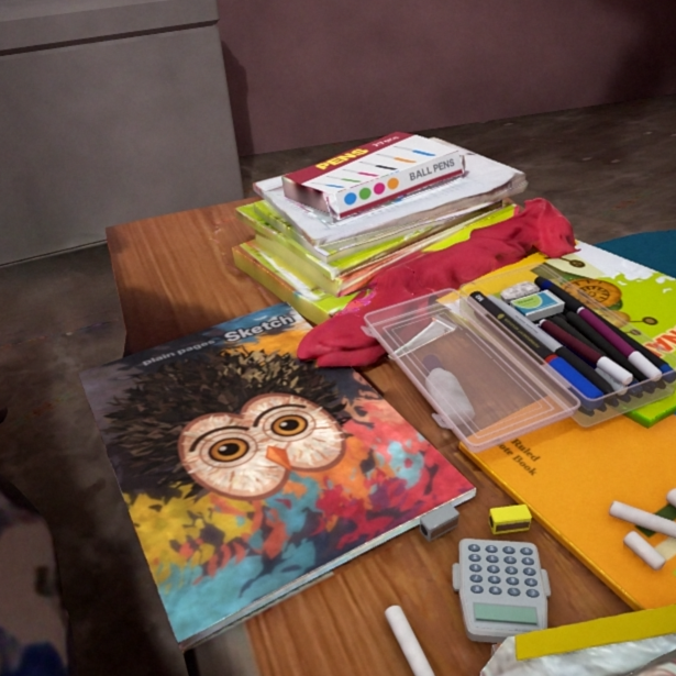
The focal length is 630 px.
Prompt: Which has the larger depth value, pixel column 339, row 385 or the maroon felt pen at column 627, row 377?
Response: pixel column 339, row 385

Prompt: Need the closer of the colourful face notebook at column 240, row 487 and the light grey calculator at column 512, row 595 to the camera.
Response: the light grey calculator

Prompt: Now find how far the clear plastic pencil case at column 438, row 333 is from the maroon felt pen at column 627, row 377. Say it as you would aloud.
Response: fourteen centimetres

Prompt: Please give distance of the colourful face notebook at column 240, row 487 from pixel column 183, row 519. Say it as you would aloud.
Response: four centimetres

Prompt: How far from the camera would you say pixel column 125, row 398 is? Say it as you would aloud.
Response: forty-eight centimetres

Prompt: Calculate the distance from pixel column 602, row 529 to the light grey calculator at column 512, row 595. Say it as you would aloud.
Response: seven centimetres

